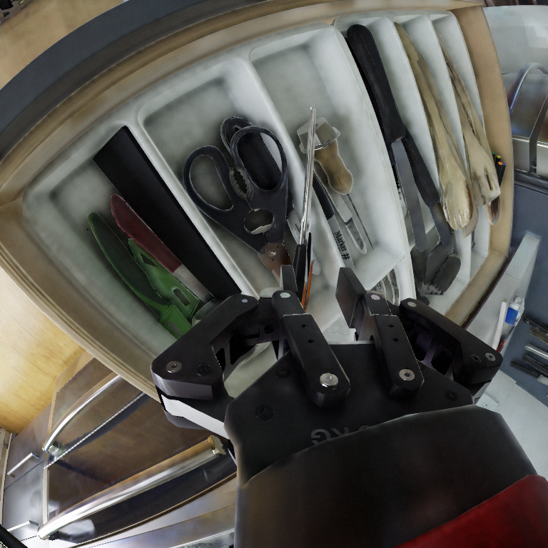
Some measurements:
State how much farther from the camera the wooden spoon at pixel <459, 191> is than the black scissors at pixel <227, 219>.
=> It's 80 mm deeper.
please estimate depth for the long black slab at pixel <135, 178>
=> 170 mm, roughly.
Is the separation between point <544, 270> and the camera under 800 mm? Yes or no?
=> yes
What is the distance between the camera and the black-handled utensils at pixel <370, 63>?
=> It's 205 mm away.
How far back from the lens is the red paring knife at pixel <145, 237>?
=> The red paring knife at pixel <145, 237> sits about 207 mm away.
How far is point <206, 399> from where the picture was taken?
=> 77 mm from the camera.
Which one is deeper in the image, point <348, 313> or point <172, 235>?
=> That would be point <172, 235>.
Estimate how far from the lens point <500, 144> is.
=> Point <500, 144> sits about 328 mm away.
